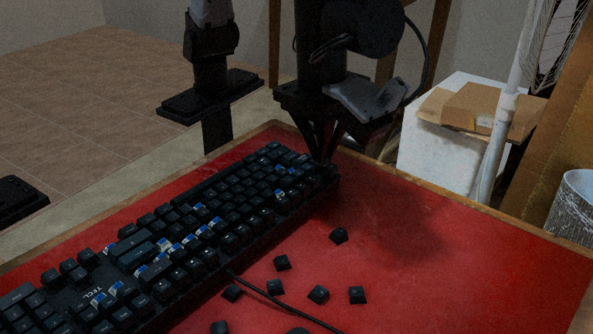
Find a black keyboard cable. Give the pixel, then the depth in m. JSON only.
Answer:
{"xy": [307, 316], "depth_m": 0.459}

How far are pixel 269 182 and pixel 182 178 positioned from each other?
0.149 m

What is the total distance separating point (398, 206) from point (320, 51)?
0.893ft

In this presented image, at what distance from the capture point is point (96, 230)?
0.572 m

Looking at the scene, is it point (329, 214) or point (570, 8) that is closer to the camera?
point (329, 214)

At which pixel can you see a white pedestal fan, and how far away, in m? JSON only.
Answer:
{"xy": [564, 22], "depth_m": 0.999}

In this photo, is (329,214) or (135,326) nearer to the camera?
(135,326)

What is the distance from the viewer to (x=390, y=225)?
22.75 inches

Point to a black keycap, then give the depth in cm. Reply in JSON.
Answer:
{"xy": [234, 295], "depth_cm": 47.5}

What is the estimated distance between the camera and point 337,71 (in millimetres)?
496

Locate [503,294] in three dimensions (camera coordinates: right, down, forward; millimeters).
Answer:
(221, 136, 487)

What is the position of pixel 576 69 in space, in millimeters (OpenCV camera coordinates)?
(457, -160, 744)

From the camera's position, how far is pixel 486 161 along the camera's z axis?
1.236 metres

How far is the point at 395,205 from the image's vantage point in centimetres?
61.1

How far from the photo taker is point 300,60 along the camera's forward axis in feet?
1.632

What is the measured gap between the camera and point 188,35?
756 millimetres

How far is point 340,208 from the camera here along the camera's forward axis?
606 mm

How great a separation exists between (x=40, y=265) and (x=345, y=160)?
1.404 ft

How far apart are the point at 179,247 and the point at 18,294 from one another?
0.156 meters

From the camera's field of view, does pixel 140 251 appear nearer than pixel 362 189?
Yes
